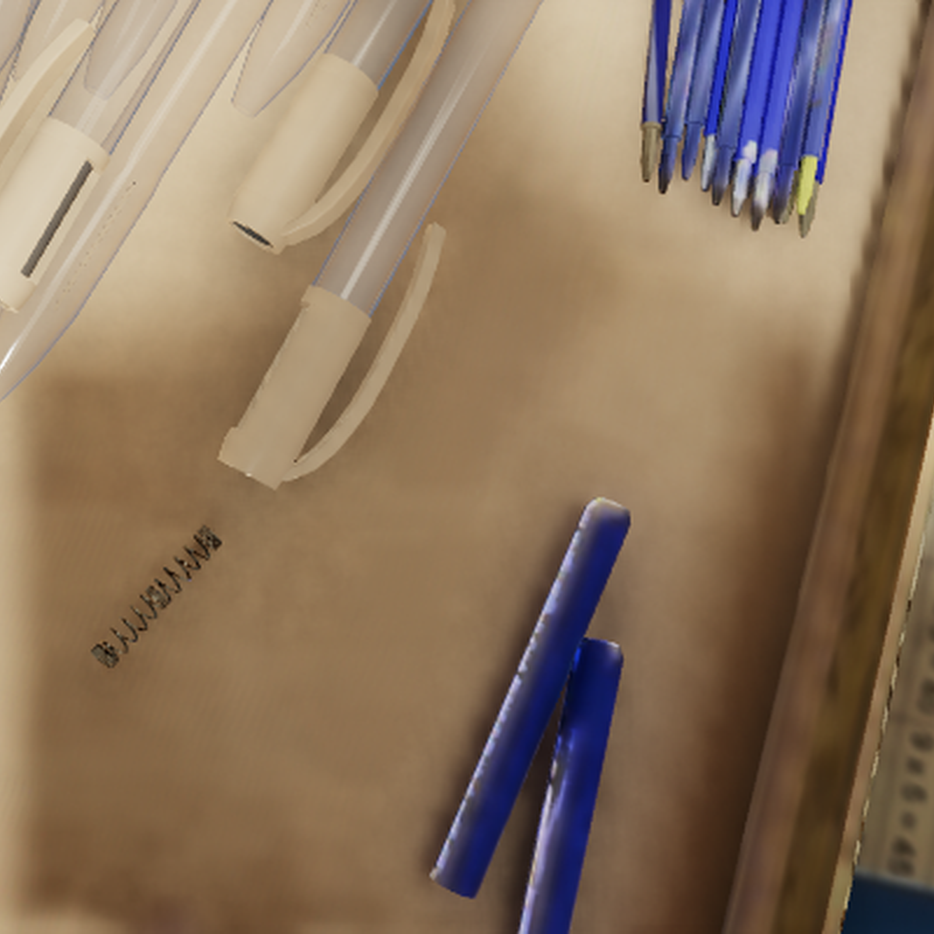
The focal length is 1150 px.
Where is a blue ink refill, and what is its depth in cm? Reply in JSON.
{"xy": [809, 152], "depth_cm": 16.6}
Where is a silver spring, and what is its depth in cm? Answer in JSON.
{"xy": [106, 659], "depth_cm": 16.1}
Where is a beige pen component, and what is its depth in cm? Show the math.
Position in the image: (8, 251)
Endpoints: (7, 99), (109, 159)
Size in pixels = √((109 − 7)² + (159 − 99)²) = 118 px
Physical size ≈ 1.6 cm
Depth = focal length × physical size / size in pixels = 1150 × 1.6 / 118 = 15.6 cm
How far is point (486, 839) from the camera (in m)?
0.155
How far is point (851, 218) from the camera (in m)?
0.171
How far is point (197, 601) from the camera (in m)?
0.166
